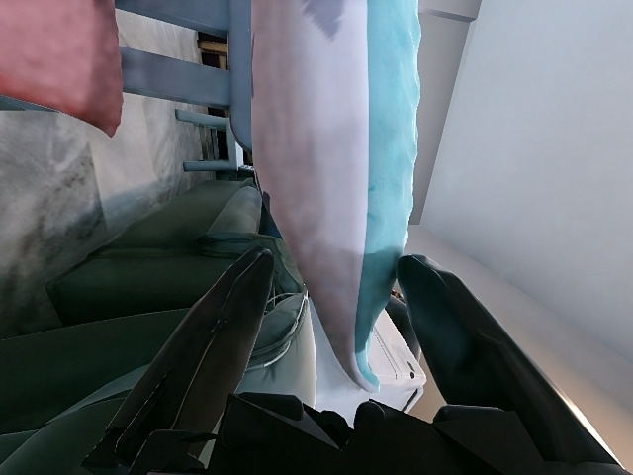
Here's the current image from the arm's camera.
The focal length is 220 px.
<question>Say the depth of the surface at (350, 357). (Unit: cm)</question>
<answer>7.3cm</answer>
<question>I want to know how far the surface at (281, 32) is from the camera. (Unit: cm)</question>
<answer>8.9cm</answer>
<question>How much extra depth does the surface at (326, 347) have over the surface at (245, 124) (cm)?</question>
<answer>29.5cm</answer>
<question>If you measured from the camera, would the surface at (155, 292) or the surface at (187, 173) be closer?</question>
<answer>The surface at (155, 292)</answer>
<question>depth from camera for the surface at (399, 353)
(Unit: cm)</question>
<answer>56.7cm</answer>
